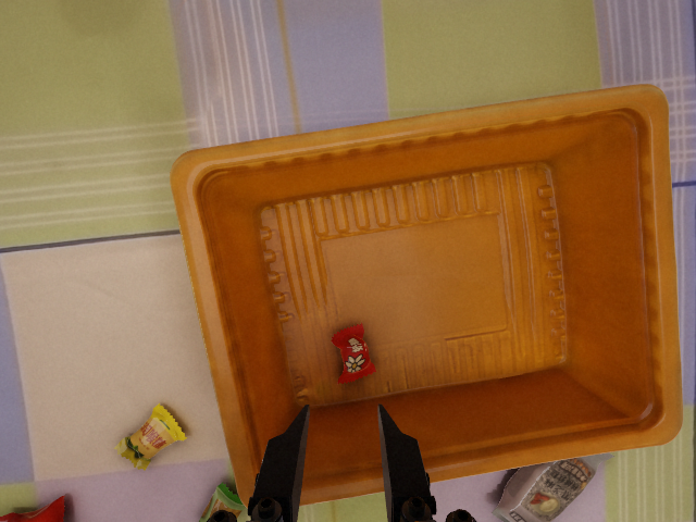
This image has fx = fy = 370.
How long would a straight line from the small red candy located at (352, 367) to the yellow wrapped candy located at (162, 426) be? Tell me briefly.

Around 14.1 cm.

How long would a straight line from pixel (273, 363) to pixel (374, 398) be? Tell me briefly.

Around 7.8 cm.

How long would a straight line from pixel (661, 22) to pixel (216, 349) be? Tell me briefly.

Around 35.5 cm.

How long would a straight line from pixel (456, 7) to pixel (430, 384) be? Tell me briefly.

Around 26.0 cm.

How far does the small red candy located at (352, 367) lie from the point of view of this shot? Answer in a sentence.

The depth is 24.3 cm.

